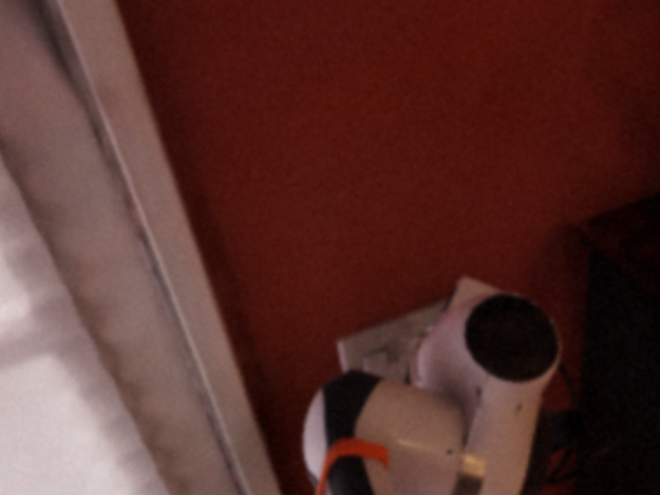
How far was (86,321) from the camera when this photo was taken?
71.0 cm

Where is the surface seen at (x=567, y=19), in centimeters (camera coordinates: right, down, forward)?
(22.0, -21.2, 71.9)

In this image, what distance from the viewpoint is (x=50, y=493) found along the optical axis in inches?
31.35

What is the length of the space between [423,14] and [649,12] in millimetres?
243

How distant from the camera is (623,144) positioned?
2.709ft

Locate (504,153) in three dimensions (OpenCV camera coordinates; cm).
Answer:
(17.8, -9.5, 77.5)

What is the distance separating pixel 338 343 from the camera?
823mm

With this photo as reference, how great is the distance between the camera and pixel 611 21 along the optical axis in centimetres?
73.8

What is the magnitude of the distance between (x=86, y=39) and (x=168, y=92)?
0.272 ft

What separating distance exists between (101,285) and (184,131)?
0.583 ft

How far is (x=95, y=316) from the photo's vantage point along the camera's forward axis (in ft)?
2.334

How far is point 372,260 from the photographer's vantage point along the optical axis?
0.787 meters

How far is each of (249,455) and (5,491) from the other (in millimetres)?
275

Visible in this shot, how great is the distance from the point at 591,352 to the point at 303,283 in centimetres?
38.5

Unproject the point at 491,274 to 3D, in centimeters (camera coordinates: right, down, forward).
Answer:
(18.4, 3.2, 85.9)

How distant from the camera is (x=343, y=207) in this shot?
0.739 meters

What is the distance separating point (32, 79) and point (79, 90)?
3.7 centimetres

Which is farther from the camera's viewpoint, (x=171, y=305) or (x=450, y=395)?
(x=171, y=305)

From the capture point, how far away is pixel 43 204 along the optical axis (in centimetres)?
63.5

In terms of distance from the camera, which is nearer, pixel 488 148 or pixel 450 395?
pixel 450 395
